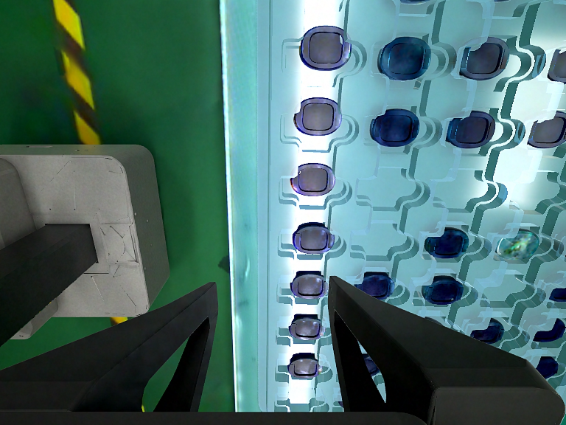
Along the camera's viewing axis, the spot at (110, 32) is 0.900 meters out.
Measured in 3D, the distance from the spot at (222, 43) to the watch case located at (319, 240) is 0.148 meters.
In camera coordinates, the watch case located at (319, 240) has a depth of 0.230 meters.
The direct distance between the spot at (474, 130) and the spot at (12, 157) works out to 0.997 meters.
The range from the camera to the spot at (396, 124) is 0.201 meters.
